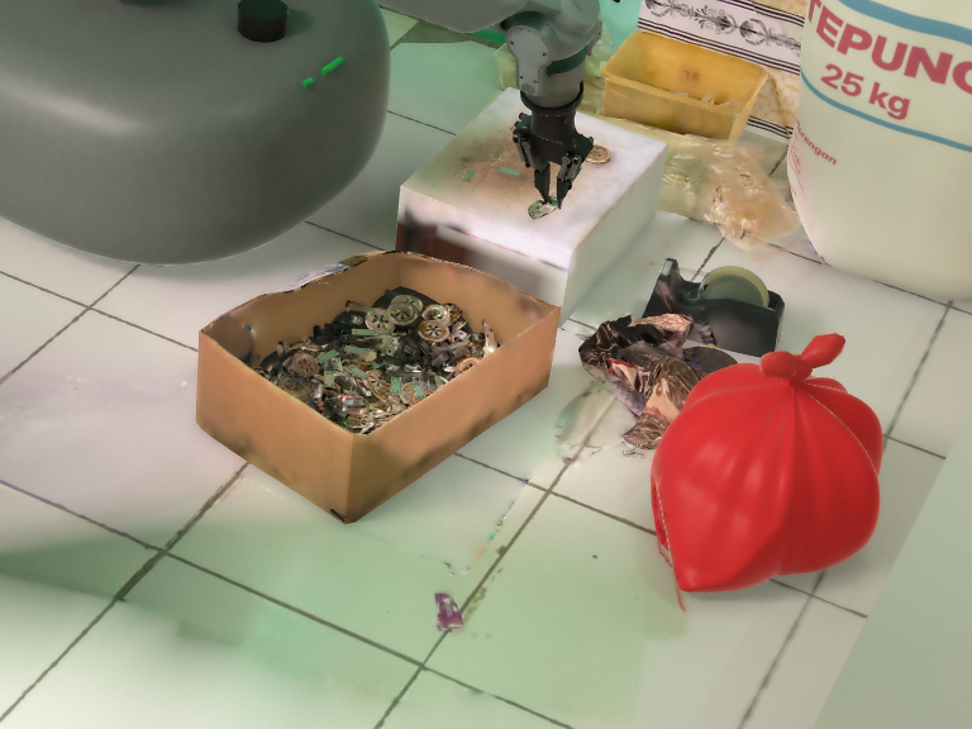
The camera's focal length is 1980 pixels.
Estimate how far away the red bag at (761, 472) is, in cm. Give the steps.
Physical span ≈ 26.2 cm
Edges: (652, 511), (881, 431)
Apparent span = √((881 − 652)² + (511 − 431)²) = 243 px
Depth = focal length × physical span / apparent span = 1980 × 26.2 / 243 = 213.5 cm
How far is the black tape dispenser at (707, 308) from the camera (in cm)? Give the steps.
Physical span ≈ 16.1 cm
Edges: (653, 290), (780, 332)
Apparent span = √((780 − 653)² + (332 − 290)²) = 134 px
Depth = focal length × physical span / apparent span = 1980 × 16.1 / 134 = 237.9 cm
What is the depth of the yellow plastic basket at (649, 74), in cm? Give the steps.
Physical span ≈ 21.9 cm
Edges: (602, 67), (751, 111)
Apparent span = √((751 − 602)² + (111 − 67)²) = 155 px
Depth = focal length × physical span / apparent span = 1980 × 21.9 / 155 = 279.8 cm
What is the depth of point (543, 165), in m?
2.324
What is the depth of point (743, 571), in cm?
203.9
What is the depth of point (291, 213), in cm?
240.4
